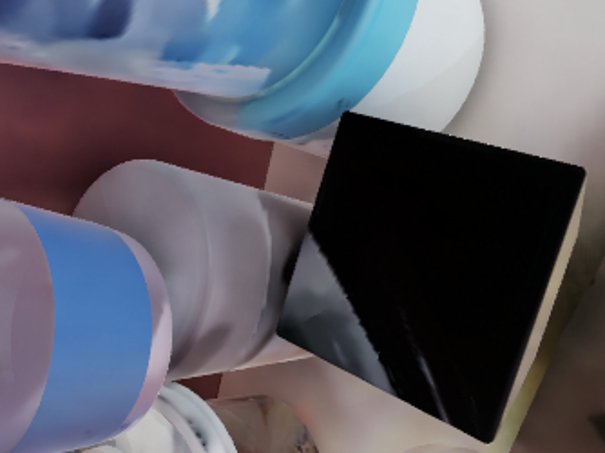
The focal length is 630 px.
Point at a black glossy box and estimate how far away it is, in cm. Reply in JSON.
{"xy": [399, 265], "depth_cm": 15.7}
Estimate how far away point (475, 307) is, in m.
0.145
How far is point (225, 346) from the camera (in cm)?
18.1
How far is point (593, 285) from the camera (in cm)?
18.3
